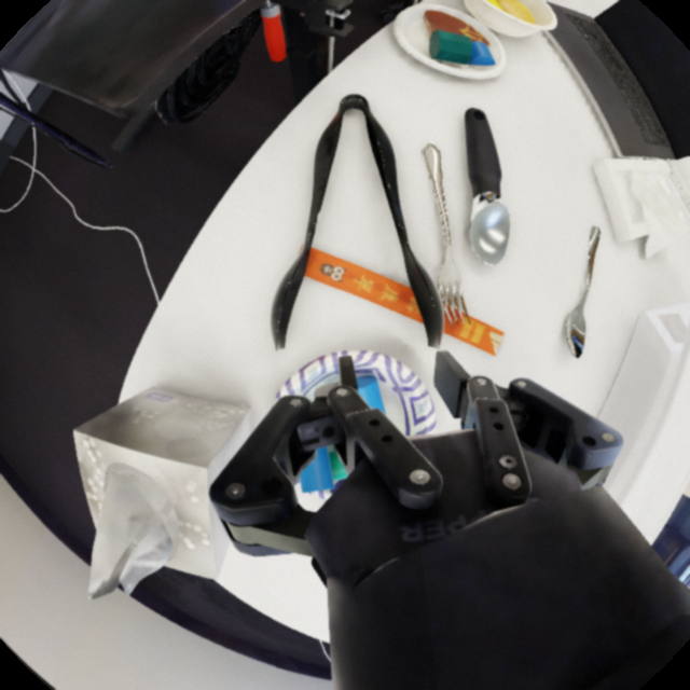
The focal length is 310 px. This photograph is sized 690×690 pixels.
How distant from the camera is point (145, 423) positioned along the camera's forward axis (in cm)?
20.5

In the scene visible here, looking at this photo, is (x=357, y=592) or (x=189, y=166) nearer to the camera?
(x=357, y=592)

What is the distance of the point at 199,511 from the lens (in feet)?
0.56

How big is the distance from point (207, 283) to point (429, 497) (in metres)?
0.28

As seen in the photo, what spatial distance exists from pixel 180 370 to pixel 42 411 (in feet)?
5.11

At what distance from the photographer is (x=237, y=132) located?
927mm

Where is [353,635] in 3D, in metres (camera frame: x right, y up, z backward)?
(0.001, -0.047, -0.035)

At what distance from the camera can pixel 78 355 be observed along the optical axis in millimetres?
995

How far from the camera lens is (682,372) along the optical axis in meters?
0.20

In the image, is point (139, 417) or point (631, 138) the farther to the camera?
point (631, 138)

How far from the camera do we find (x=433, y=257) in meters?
0.29

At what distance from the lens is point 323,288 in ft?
0.94

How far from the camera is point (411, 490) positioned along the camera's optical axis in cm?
6.7

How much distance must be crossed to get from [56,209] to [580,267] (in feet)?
5.91

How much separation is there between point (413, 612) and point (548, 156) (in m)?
0.43

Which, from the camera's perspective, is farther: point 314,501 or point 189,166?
point 189,166

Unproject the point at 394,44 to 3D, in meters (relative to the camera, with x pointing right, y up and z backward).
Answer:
(0.059, 0.362, -0.250)
